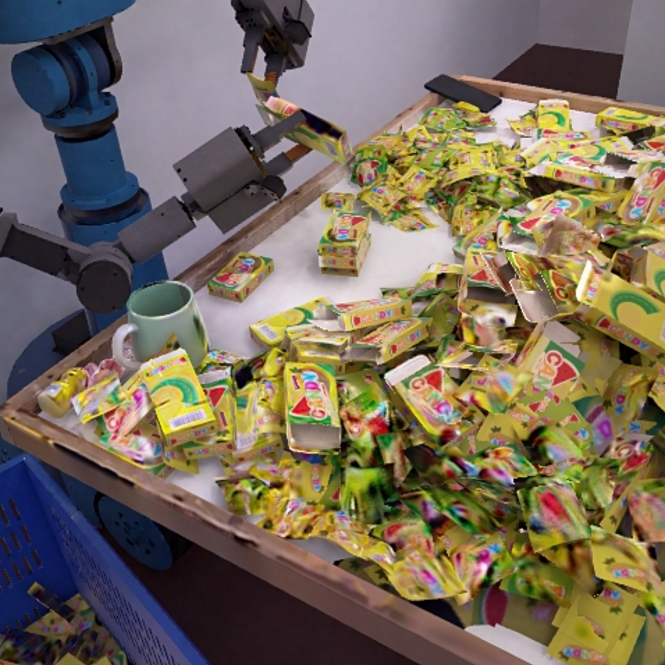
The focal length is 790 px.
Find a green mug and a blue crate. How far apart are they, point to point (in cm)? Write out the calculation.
Green mug: pixel (159, 312), depth ≈ 100.8 cm
Blue crate: pixel (32, 495), depth ≈ 126.6 cm
Offset across the image ≈ 38.8 cm
Depth offset = 126.6 - 100.8 = 25.8 cm
Straight-line distance = √(offset across the image² + depth offset²) = √(38.8² + 25.8²) = 46.6 cm
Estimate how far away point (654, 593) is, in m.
0.64
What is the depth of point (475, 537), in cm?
73.1
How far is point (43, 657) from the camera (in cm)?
124.2
